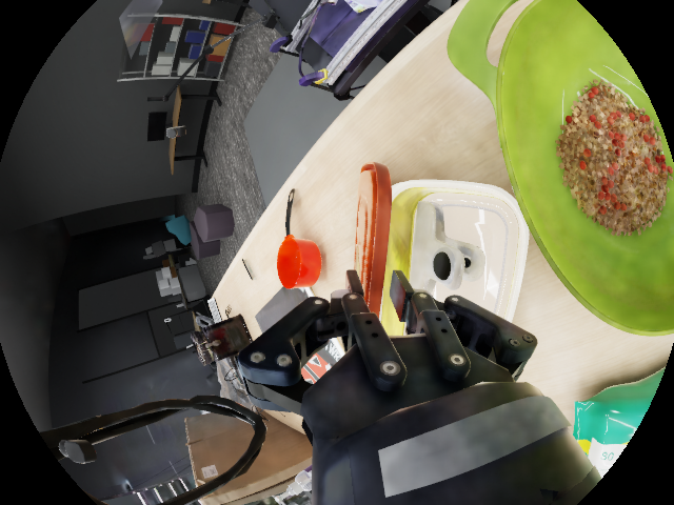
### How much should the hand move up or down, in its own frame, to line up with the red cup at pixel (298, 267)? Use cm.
Down 6.8 centimeters.

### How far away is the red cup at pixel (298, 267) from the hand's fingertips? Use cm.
About 22.1 centimeters.

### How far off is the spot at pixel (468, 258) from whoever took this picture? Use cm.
About 17.8 centimeters.

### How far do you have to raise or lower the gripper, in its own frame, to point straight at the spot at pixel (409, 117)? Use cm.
Up 13.7 centimeters.

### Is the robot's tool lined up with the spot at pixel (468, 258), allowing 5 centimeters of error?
No.

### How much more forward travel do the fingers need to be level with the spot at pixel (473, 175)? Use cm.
About 2.9 centimeters.

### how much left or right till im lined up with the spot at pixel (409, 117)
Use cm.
Right 4.7 centimeters.

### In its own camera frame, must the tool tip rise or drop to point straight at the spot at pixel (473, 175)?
Up.

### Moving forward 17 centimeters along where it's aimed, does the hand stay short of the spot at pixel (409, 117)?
No.

